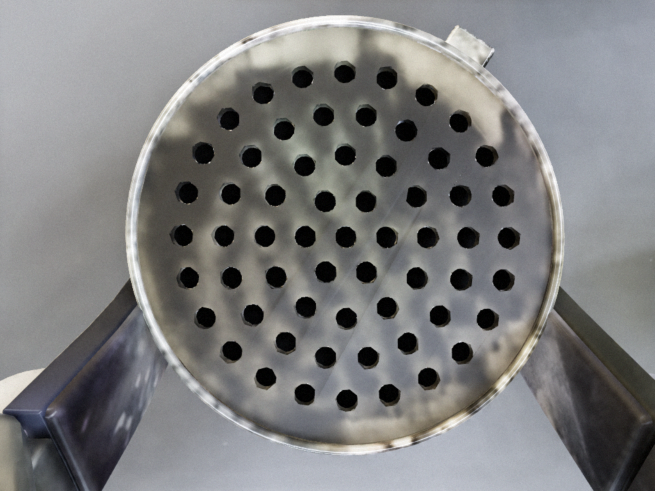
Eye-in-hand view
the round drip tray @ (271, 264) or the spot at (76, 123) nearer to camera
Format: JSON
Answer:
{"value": "round drip tray @ (271, 264)"}
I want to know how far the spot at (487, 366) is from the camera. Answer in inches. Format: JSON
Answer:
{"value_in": 3.2}
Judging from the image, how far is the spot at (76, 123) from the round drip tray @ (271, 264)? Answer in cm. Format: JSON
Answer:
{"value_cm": 12.9}
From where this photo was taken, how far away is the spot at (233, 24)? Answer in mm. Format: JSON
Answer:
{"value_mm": 156}
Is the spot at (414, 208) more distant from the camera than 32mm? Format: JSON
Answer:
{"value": true}
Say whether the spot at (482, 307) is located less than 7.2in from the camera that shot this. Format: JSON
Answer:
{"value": true}
